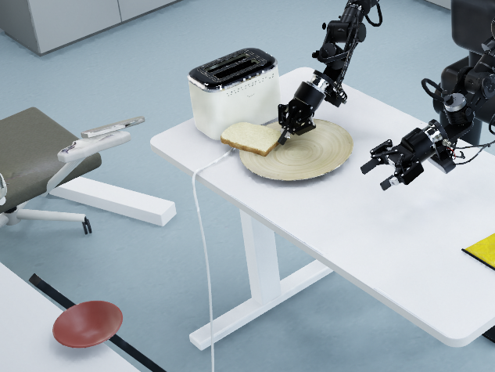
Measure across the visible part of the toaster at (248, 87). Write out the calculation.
Physical span ≈ 25.5 cm
Edge pixels: (192, 108), (279, 76)
Apparent span = √((279 - 192)² + (108 - 76)²) = 93 px
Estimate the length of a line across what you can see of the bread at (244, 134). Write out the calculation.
Physical span ≈ 15.1 cm
Edge pixels: (225, 129), (277, 145)
Apparent span = √((277 - 225)² + (145 - 129)²) = 54 px
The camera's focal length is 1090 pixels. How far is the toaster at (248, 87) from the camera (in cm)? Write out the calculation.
Depth = focal length · physical span / apparent span = 1090 · 25.5 / 93 = 298.9 cm
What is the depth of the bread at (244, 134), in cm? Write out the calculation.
Depth = focal length · physical span / apparent span = 1090 · 15.1 / 54 = 304.8 cm
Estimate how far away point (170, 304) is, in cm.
357.2
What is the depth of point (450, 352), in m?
3.266
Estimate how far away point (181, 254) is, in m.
3.800
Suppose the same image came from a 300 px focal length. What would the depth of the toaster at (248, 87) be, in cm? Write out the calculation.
Depth = focal length · physical span / apparent span = 300 · 25.5 / 93 = 82.3 cm
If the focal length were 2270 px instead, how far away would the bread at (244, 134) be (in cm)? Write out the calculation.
Depth = focal length · physical span / apparent span = 2270 · 15.1 / 54 = 634.8 cm
